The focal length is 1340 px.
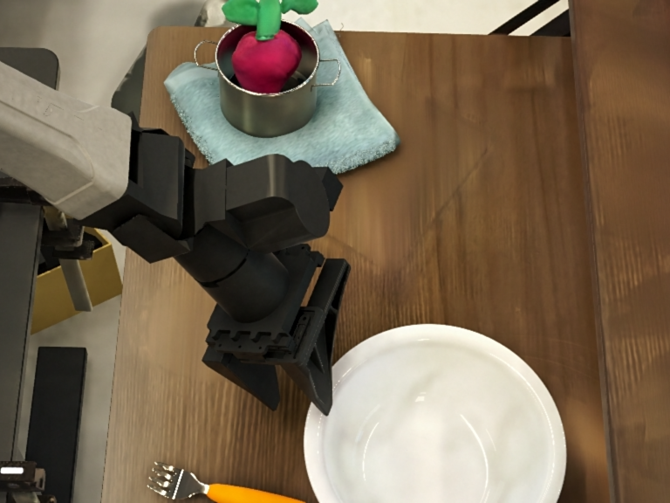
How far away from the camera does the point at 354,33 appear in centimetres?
134.9

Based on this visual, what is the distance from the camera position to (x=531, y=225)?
4.097ft

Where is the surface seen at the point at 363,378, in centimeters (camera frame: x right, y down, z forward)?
(2.4, 10.6, 111.5)

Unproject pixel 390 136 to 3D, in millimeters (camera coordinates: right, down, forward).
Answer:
(52, -108, 1267)

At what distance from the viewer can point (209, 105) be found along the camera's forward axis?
1.27 metres

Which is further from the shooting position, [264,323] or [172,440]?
[172,440]

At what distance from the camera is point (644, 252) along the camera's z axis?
3.577 feet

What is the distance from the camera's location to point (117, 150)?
0.88 meters

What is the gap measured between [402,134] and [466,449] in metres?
0.32

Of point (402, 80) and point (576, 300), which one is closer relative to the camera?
point (576, 300)

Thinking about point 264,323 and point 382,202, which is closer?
point 264,323

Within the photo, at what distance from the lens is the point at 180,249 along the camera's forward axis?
3.048 feet

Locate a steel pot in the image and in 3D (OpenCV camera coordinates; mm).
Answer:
[250,110], at (-77, -128, 1220)

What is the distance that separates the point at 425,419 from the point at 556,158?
30.1cm

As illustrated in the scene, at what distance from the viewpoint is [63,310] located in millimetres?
1896

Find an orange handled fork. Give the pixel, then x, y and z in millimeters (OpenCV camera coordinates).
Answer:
(181, 489), at (-127, 197, 1108)

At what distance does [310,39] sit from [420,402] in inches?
13.74

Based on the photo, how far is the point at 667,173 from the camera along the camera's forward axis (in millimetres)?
1128
